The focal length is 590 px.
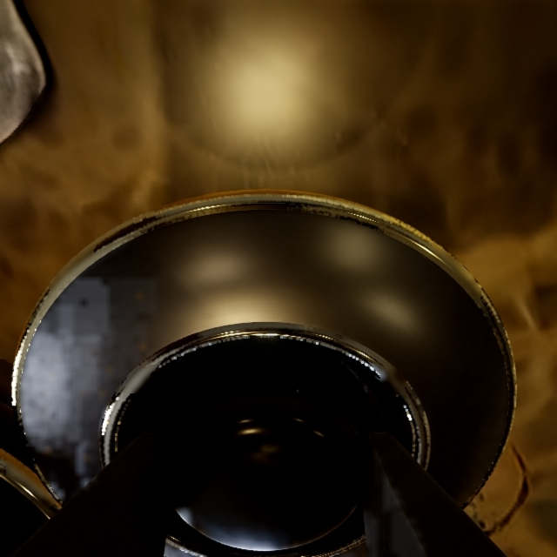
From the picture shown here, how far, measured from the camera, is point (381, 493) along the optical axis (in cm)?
7.2

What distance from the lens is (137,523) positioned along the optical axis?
2.67 inches

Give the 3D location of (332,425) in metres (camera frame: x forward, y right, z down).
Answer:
(0.079, 0.007, 0.020)

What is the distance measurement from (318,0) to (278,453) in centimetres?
11.7

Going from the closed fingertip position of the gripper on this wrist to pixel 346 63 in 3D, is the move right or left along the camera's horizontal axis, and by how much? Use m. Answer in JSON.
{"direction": "right", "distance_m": 0.020}

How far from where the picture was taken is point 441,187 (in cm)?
16.8

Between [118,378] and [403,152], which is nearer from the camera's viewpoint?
[118,378]

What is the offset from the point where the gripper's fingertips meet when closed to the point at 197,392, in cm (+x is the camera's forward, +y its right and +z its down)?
(0.9, -1.1, -0.9)

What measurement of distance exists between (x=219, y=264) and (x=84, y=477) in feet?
0.139

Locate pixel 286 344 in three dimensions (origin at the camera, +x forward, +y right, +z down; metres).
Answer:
(0.089, 0.001, 0.010)

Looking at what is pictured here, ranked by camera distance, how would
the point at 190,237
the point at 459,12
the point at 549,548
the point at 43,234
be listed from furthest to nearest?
the point at 549,548 → the point at 43,234 → the point at 459,12 → the point at 190,237

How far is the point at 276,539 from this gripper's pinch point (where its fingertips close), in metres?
0.011

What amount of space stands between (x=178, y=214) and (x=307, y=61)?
95 mm

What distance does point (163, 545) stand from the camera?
8.3cm

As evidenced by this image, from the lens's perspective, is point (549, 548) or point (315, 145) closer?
point (315, 145)

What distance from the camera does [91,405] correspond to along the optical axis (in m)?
0.083

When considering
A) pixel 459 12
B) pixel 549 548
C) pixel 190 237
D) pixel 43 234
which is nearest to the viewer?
pixel 190 237

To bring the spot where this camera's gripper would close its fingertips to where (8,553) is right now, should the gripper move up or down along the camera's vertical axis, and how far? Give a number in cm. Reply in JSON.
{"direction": "down", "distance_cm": 5.3}

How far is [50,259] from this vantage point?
0.606 feet

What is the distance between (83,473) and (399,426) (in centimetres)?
4.9

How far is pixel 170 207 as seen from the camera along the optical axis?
2.99 inches

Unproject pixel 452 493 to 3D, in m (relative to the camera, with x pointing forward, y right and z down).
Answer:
(0.096, 0.028, 0.035)

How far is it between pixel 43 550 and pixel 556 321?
17.3 centimetres

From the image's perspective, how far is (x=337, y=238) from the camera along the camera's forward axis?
7.6cm

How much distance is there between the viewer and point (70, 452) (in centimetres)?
8.9

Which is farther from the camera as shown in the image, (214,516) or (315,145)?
(315,145)

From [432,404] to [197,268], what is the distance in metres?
0.038
